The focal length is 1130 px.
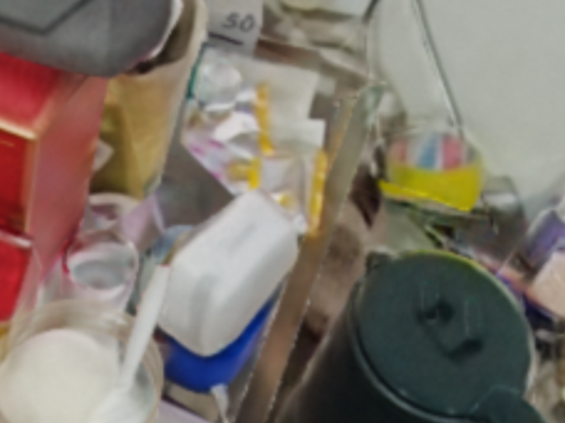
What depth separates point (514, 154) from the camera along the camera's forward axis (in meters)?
1.07

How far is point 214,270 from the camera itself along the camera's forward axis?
701mm

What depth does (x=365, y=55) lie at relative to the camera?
1032 millimetres

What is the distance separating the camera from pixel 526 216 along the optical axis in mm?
1126

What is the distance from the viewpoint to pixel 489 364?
784 millimetres

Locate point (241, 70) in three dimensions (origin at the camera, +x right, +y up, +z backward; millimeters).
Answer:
(-33, 115, -921)

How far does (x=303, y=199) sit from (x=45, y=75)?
361 mm

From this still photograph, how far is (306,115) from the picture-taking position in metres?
0.93

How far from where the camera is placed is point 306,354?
41.19 inches

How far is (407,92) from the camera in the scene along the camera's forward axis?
3.446ft

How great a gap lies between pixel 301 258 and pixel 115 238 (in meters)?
0.20

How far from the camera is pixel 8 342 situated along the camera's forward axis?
649 mm

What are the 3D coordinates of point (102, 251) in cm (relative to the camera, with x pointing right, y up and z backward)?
(-11.6, -2.5, -74.9)

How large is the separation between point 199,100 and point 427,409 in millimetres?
307

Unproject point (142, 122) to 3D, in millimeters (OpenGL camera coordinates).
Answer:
(-98, 63, -804)
